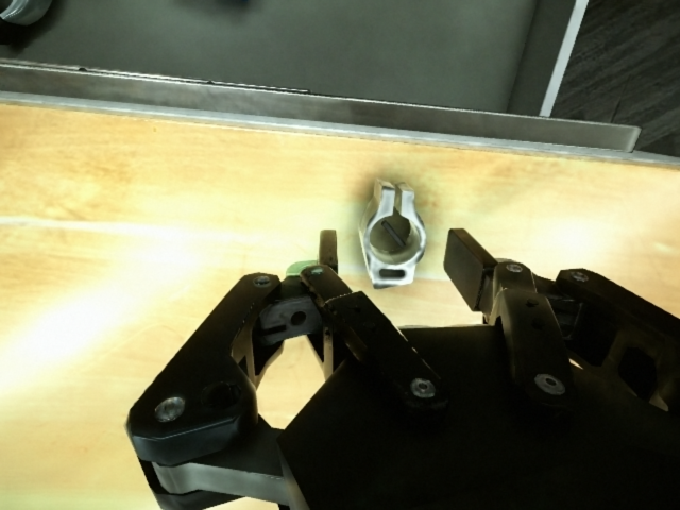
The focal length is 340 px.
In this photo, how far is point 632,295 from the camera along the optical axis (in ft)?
0.332

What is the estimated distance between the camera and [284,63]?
1.072ft

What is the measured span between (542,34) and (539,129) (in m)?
0.151

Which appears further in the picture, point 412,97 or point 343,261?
point 412,97

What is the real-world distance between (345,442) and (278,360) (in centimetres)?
16.4

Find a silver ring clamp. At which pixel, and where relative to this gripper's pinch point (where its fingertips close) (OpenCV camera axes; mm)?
(386, 265), offset (-1, 9, 7)

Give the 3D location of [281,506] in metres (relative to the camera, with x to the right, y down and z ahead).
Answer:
(-0.012, 0.050, 0.067)

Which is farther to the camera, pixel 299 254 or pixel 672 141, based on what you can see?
pixel 672 141

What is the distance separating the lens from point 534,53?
0.311m

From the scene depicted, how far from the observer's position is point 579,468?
3.3 cm

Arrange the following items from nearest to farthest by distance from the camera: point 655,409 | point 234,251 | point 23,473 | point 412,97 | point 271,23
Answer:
point 655,409, point 234,251, point 23,473, point 271,23, point 412,97

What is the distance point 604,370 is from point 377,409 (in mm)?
81

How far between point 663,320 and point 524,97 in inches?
11.83

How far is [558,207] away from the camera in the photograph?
0.180 m

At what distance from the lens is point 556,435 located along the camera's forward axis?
6.3 cm

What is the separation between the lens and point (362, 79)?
33.5cm

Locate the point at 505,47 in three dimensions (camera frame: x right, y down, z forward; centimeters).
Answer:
(16.1, -20.2, 32.8)

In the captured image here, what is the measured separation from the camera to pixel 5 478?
254mm
